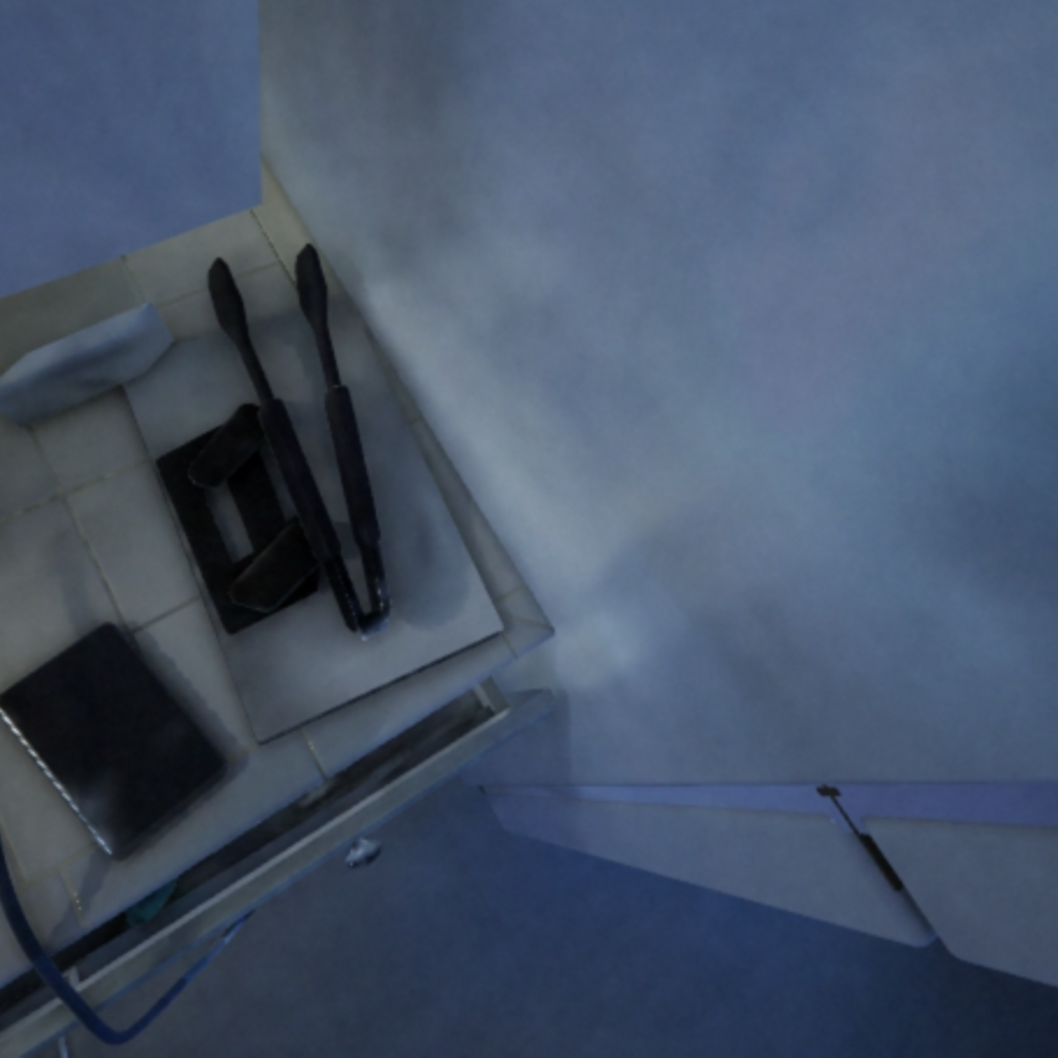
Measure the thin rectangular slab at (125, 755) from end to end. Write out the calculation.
Actual size ~ 12.9 cm
Edge pixels: (49, 660), (175, 818)
Apparent size = sqrt((175 - 49)**2 + (818 - 660)**2) = 202 px
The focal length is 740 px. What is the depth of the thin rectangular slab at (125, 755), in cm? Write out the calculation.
Depth = focal length * actual size / apparent size = 740 * 12.9 / 202 = 47.3 cm
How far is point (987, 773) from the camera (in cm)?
24.9
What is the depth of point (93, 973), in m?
0.497
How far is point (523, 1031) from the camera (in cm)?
125.7
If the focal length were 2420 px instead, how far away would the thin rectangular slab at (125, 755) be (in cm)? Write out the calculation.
Depth = focal length * actual size / apparent size = 2420 * 12.9 / 202 = 154.5 cm
